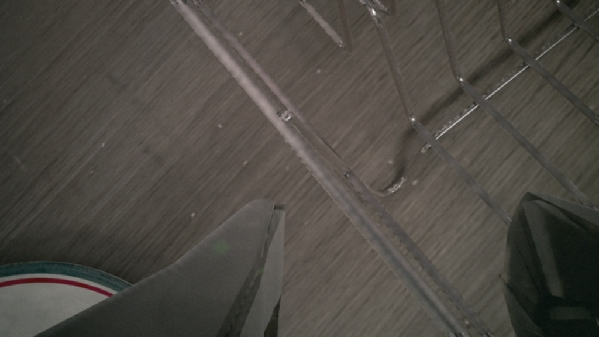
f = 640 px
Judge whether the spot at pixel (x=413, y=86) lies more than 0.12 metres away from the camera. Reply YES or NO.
YES
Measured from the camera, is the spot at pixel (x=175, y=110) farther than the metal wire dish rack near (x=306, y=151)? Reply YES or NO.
YES
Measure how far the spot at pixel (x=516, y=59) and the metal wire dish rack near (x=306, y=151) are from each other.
Around 0.159 metres
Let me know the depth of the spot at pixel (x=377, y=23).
Around 0.207 metres
